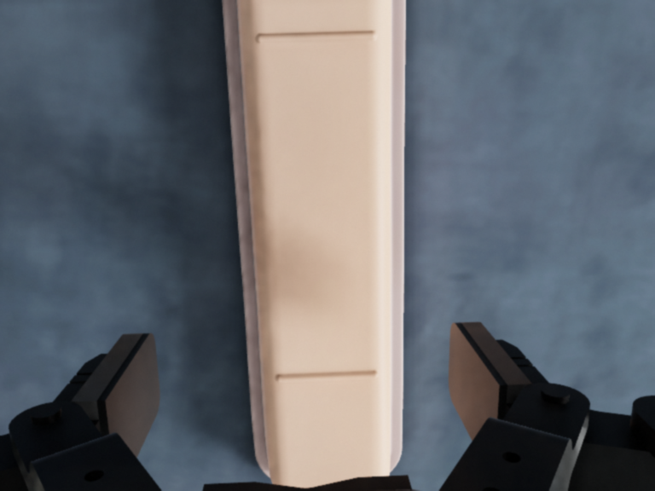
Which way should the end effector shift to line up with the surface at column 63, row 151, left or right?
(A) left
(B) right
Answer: A
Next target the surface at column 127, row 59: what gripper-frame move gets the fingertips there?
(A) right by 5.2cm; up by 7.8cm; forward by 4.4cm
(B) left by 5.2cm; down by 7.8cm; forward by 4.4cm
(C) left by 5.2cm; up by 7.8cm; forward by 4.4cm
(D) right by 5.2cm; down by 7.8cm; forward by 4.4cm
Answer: C
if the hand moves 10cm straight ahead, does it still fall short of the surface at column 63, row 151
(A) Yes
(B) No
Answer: B
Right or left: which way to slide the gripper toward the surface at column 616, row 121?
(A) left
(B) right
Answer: B
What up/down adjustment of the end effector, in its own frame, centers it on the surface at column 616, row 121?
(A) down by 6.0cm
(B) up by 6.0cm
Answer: B
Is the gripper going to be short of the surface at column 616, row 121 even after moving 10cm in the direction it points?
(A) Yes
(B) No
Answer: B
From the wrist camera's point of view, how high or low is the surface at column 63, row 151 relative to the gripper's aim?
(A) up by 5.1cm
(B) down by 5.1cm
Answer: A
